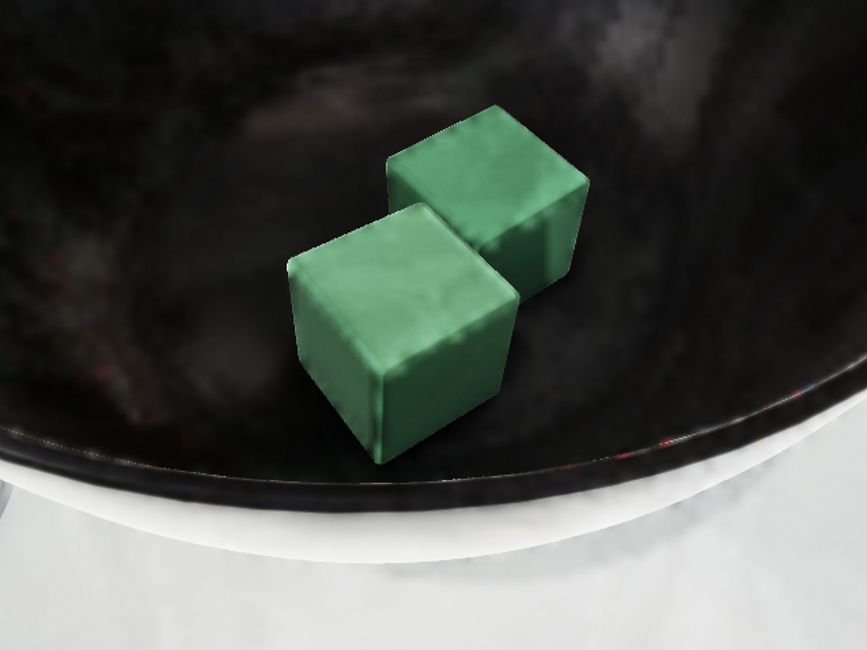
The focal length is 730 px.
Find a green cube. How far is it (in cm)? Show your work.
Position in the image: (515, 188)
Opposite edges: (419, 142), (573, 249)
Span in pixels = √((573 − 419)² + (249 − 142)²) = 188 px
Physical span ≈ 3.4 cm
Distance = focal length × physical span / span in pixels = 730 × 3.4 / 188 = 13.2 cm
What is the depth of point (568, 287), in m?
0.141
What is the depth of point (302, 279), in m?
0.105
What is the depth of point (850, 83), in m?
0.127
